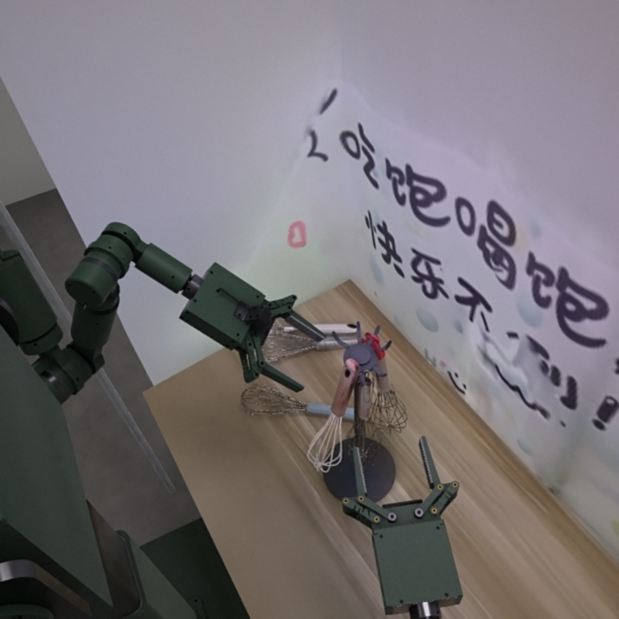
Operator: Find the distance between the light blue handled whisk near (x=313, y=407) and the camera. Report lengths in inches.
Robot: about 51.8 inches
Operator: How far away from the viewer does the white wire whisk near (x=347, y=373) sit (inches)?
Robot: about 36.0 inches
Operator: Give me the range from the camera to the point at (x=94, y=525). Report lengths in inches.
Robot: about 35.9 inches
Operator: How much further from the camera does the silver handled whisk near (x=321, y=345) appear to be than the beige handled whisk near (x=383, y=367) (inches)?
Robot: about 17.8 inches
